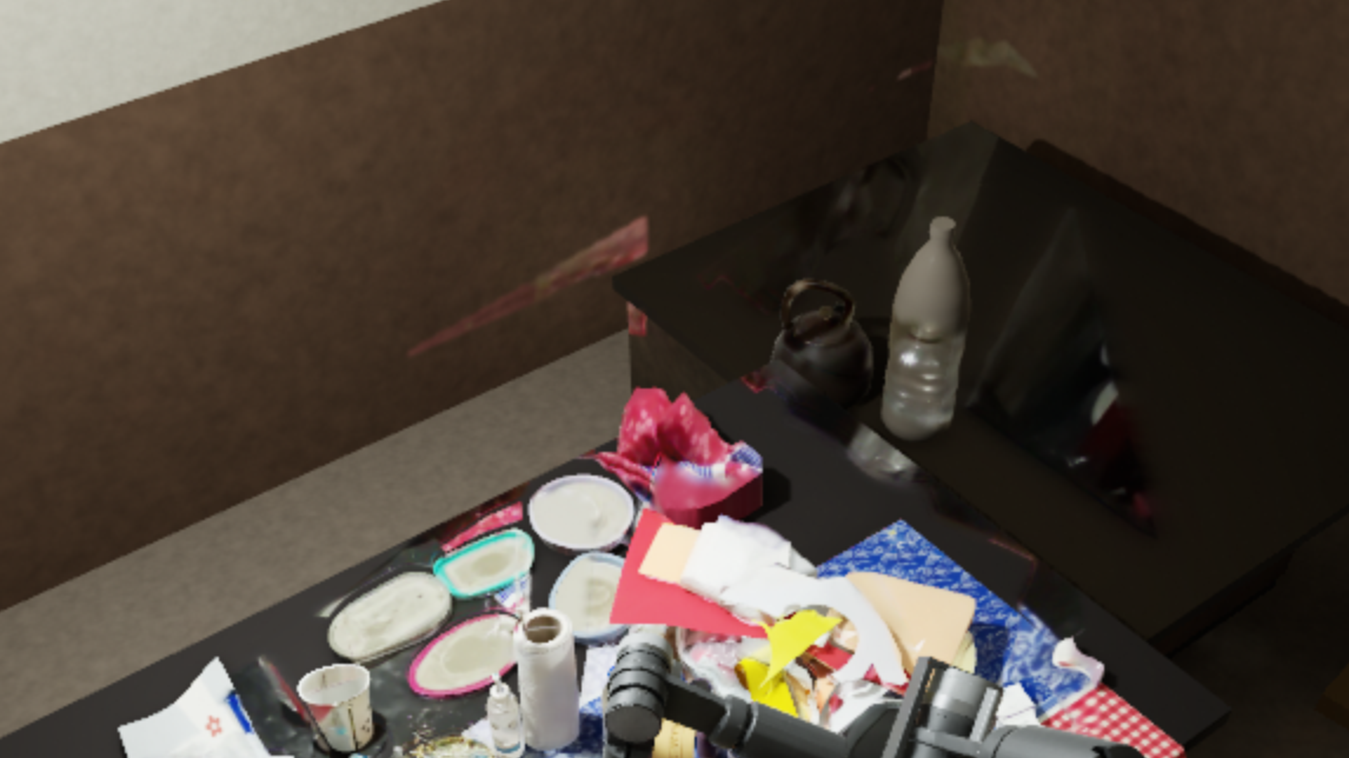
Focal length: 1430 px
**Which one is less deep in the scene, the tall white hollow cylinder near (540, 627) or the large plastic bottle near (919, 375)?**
The tall white hollow cylinder.

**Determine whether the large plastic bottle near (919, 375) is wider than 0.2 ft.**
Yes.

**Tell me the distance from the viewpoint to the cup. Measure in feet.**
About 6.0 ft.

